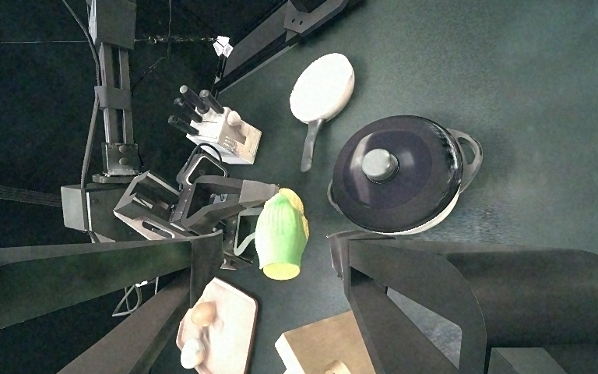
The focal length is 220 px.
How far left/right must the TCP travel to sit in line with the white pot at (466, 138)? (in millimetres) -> It comes to 155 millimetres right.
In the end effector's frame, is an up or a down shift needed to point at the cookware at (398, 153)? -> In the gripper frame, the vertical direction toward the cookware at (398, 153) is up.
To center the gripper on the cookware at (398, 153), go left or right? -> It's right for the cookware at (398, 153).
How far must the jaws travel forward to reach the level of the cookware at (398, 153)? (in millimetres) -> Approximately 103 millimetres.
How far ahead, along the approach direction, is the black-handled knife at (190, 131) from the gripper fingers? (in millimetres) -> 275 millimetres ahead.
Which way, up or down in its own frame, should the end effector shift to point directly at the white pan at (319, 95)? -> In the gripper's frame, pointing straight at the white pan at (319, 95) requires the gripper to move up.
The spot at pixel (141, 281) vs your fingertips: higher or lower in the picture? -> In the picture, the spot at pixel (141, 281) appears lower than the fingertips.
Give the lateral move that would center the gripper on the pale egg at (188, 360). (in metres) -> Roughly 0.176 metres left for the pale egg at (188, 360).
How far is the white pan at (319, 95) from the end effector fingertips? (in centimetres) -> I'd put it at 34.8 centimetres.
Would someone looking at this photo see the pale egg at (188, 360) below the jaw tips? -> Yes.
